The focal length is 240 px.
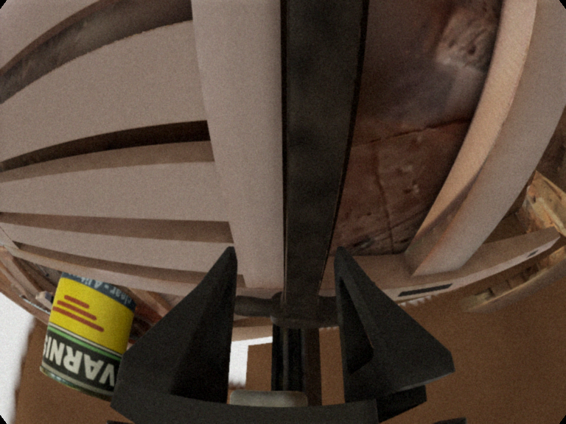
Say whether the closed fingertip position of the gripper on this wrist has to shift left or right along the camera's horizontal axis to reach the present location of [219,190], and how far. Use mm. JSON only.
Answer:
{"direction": "left", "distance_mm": 35}

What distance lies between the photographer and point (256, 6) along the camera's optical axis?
0.061 m

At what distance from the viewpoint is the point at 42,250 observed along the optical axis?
0.216 meters

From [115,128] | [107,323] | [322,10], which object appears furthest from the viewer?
[107,323]

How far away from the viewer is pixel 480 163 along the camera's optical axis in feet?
0.374

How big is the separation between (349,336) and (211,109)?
0.117m

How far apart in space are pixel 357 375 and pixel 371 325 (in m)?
0.029

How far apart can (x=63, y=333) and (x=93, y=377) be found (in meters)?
0.082

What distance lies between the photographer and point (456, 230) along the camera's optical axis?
6.17 inches

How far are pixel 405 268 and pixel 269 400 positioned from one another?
1.292ft

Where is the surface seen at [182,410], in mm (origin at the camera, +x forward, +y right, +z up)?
(41, -25, -48)

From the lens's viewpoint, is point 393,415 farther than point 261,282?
No

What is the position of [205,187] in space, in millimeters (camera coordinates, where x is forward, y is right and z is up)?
(123, -42, 13)

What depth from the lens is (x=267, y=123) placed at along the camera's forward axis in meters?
0.096

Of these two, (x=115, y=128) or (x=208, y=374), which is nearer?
(x=208, y=374)

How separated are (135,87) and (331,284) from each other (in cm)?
20.4

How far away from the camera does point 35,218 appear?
0.564 feet

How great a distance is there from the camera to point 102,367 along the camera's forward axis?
239 mm

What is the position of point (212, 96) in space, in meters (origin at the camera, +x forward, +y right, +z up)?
(0.086, -0.028, 0.047)

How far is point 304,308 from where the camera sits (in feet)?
0.570

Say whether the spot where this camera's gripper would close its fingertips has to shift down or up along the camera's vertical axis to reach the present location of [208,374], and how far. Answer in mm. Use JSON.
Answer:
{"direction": "down", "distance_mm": 37}

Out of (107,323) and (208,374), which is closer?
(208,374)

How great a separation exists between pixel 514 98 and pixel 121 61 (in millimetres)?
196

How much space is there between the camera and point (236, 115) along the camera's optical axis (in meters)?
0.093

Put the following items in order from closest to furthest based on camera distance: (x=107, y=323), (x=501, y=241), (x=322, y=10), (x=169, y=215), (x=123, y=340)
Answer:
(x=322, y=10)
(x=169, y=215)
(x=501, y=241)
(x=107, y=323)
(x=123, y=340)

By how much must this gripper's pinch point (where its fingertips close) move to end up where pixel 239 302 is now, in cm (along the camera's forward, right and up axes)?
(8.1, -4.0, -5.9)

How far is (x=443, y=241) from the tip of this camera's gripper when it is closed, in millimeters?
139
